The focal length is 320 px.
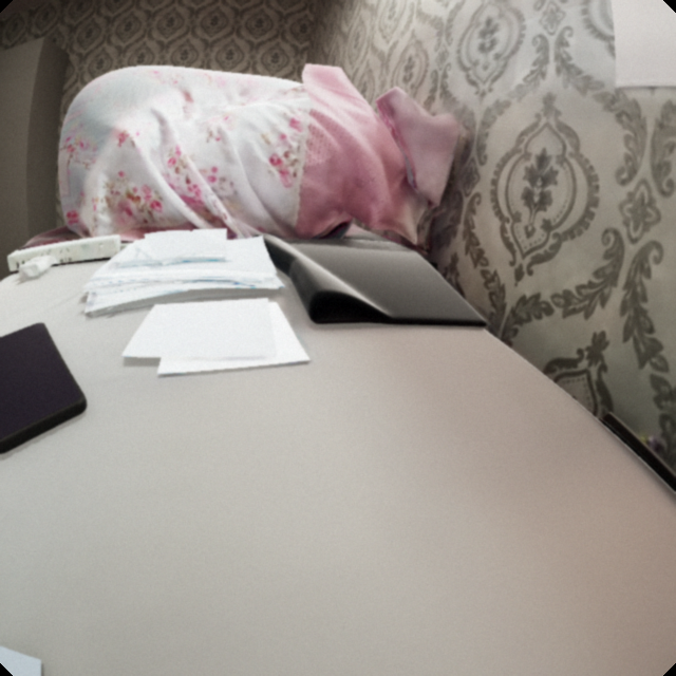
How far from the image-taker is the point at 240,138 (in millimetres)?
442

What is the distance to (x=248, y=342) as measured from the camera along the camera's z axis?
232 millimetres

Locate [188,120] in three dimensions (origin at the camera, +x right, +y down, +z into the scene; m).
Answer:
(-0.292, -0.423, 0.485)

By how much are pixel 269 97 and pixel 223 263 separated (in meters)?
0.453

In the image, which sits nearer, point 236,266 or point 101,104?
point 236,266

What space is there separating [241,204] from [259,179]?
55 millimetres

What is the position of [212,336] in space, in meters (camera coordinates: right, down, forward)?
(-0.095, -0.001, 0.233)

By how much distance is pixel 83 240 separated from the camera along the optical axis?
39.5 cm

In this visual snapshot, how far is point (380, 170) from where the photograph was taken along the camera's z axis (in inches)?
21.04

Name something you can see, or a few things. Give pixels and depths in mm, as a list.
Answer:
- white power strip [96, 249]: 395 mm
- pink floral bedding [180, 133]: 436 mm

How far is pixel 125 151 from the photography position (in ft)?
1.345

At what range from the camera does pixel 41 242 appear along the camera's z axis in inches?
15.20

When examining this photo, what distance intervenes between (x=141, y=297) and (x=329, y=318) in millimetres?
181

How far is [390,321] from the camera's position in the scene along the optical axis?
303mm

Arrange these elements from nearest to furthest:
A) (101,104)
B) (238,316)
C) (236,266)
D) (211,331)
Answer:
(211,331)
(238,316)
(236,266)
(101,104)

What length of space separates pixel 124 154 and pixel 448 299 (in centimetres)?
57.8

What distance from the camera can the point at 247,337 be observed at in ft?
0.783

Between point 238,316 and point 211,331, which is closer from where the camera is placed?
point 211,331
